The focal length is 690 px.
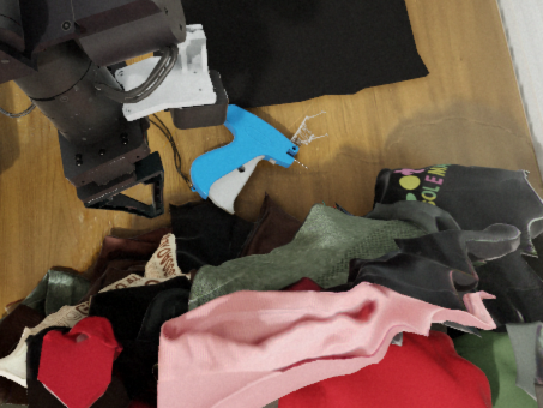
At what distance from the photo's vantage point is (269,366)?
55.4 cm

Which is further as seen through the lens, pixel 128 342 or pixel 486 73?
pixel 486 73

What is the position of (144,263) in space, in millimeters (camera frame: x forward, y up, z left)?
(782, -67, 143)

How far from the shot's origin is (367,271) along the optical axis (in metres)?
0.567

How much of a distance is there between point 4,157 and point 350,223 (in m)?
0.417

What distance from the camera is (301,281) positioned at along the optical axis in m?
0.613

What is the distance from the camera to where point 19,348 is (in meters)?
0.641

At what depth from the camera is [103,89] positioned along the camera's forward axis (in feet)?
1.557

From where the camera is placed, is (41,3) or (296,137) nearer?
(41,3)

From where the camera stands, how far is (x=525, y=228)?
28.85 inches

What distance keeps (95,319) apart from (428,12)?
624 mm

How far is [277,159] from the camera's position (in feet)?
2.772

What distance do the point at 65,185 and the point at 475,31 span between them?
1.927ft

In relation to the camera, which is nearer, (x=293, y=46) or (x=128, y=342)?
(x=128, y=342)

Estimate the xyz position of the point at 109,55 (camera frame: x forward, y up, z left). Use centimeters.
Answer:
(44.4, 9.6, 10.5)

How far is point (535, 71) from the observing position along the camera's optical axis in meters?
0.979

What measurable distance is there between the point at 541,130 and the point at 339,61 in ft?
1.030
